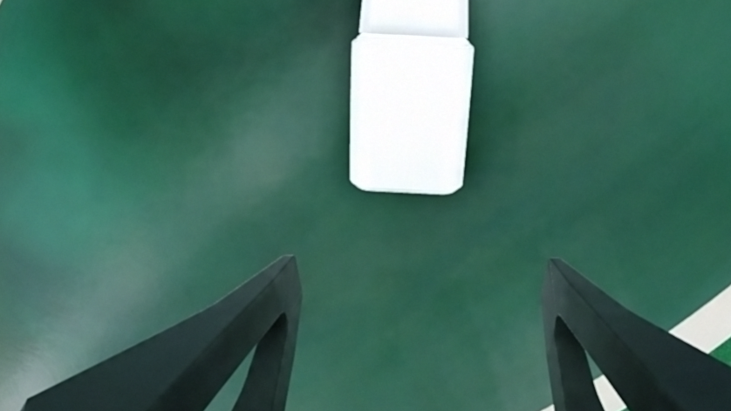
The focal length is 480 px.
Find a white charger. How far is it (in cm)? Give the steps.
Position in the image: (425, 23)
Edges: (352, 51), (472, 58)
Span in pixels = √((472 − 352)² + (58 − 51)²) = 120 px
True span ≈ 3.6 cm
Distance = focal length × true span / span in pixels = 480 × 3.6 / 120 = 14.4 cm
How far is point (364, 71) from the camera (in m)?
0.14
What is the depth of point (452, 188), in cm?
15.4
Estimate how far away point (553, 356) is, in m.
0.10
